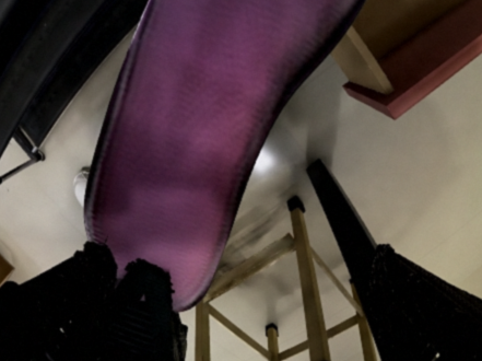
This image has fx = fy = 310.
To grasp the surface at (433, 72), the jaws have to slide right.
With respect to the gripper tips, the lateral displacement of the surface at (215, 19) is 1.0 centimetres left.
Aligning the TCP with the surface at (169, 248) requires a shift to the left.
Along where the gripper points, the separation between its tips and the surface at (169, 248) is 2.6 centimetres.
